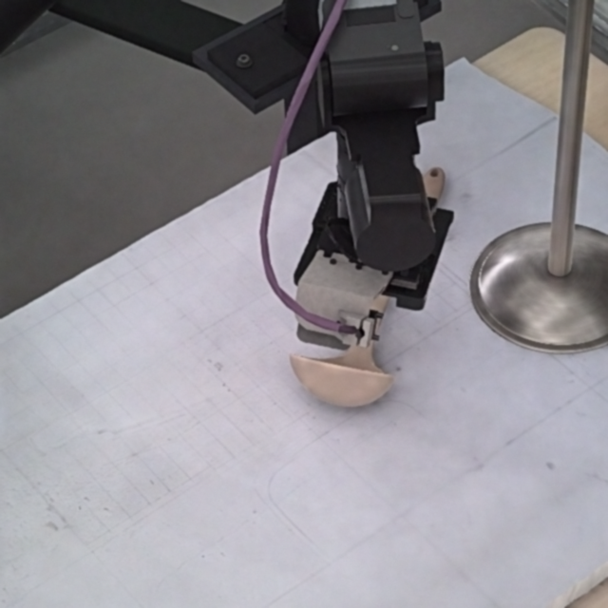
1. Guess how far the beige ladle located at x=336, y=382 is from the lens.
1.58 metres, roughly.
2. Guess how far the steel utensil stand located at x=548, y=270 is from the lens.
1.68 metres, roughly.
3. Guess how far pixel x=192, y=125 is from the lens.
2.82 metres, roughly.
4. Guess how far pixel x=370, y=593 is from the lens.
1.50 metres, roughly.
